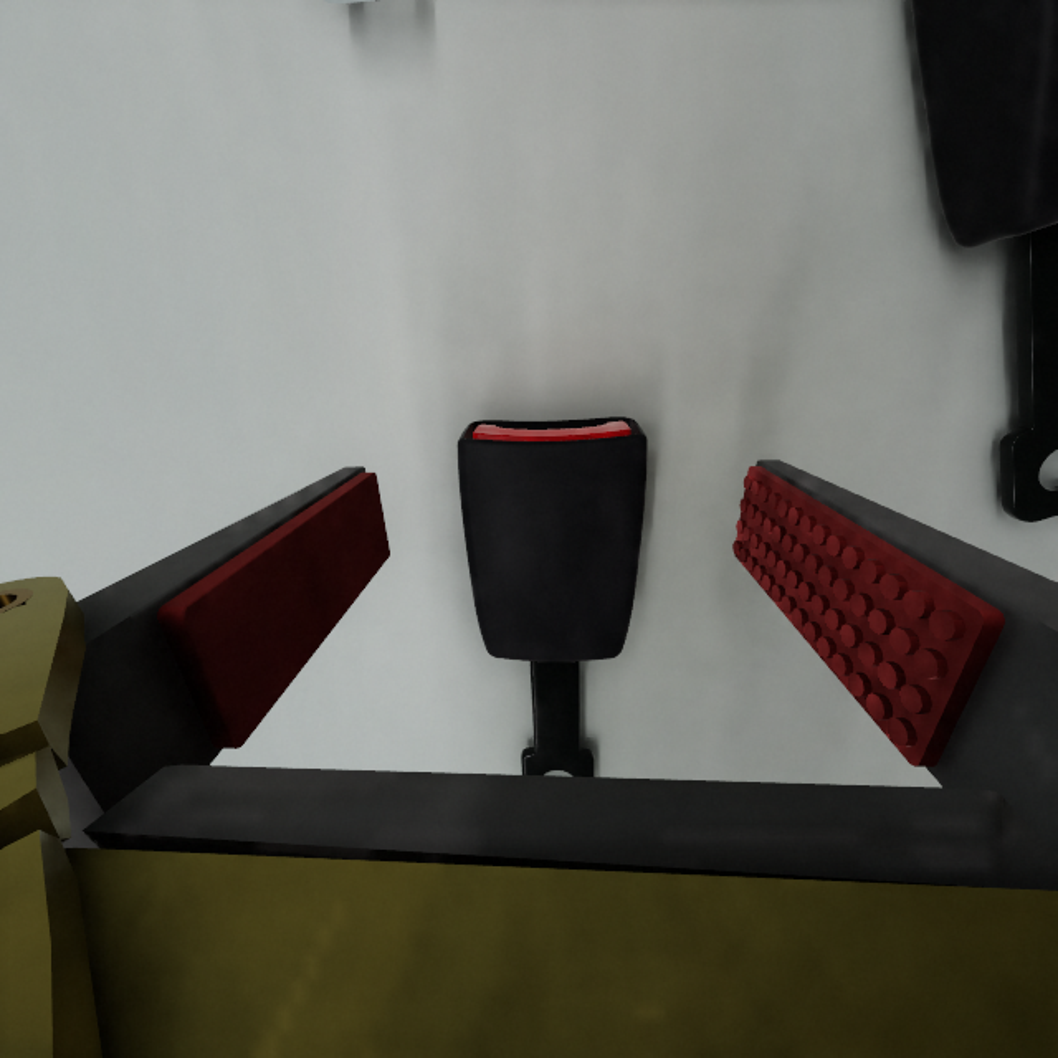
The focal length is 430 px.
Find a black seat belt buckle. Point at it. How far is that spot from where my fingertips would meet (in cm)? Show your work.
Where the fingertips would meet: pixel (556, 496), depth ~ 11.0 cm
Black seat belt buckle: pixel (531, 595), depth ~ 12.3 cm
Ahead = object depth - fingertip depth = 12.3 - 11.0 = 1.3 cm
Right of the fingertips ~ -0.6 cm
Down from the fingertips ~ 2.7 cm
Total distance = sqrt(ahead**2 + right**2 + down**2) = sqrt(1.3**2 + (-0.6)**2 + 2.7**2) = 3.1 cm
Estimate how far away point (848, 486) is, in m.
0.139
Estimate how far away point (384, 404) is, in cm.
13.8
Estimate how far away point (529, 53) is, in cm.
10.9
